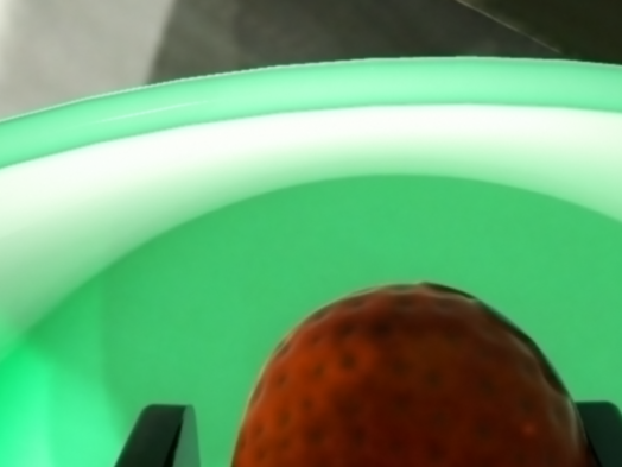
Input: Quick one: depth of the spot at [19, 67] (cm)?
Output: About 12.3 centimeters.
Input: Guess how far the spot at [224, 5] is from the lens. (Unit: cm)
Output: About 11.8 centimeters.
Input: How far apart are the spot at [134, 11] and the spot at [401, 12] in real space, point to point (cm)?
Output: About 3.7 centimeters.
Input: Report the point-to-point distance between the spot at [19, 67] and the spot at [273, 64]. (Unit: cm)
Output: About 3.6 centimeters.
Input: Work out how far the spot at [134, 11] is from the camera's viewpoint. (Unit: cm)
Output: About 11.9 centimeters.
Input: How far back from the lens is the spot at [273, 64] (cm)?
Output: About 12.0 centimeters.
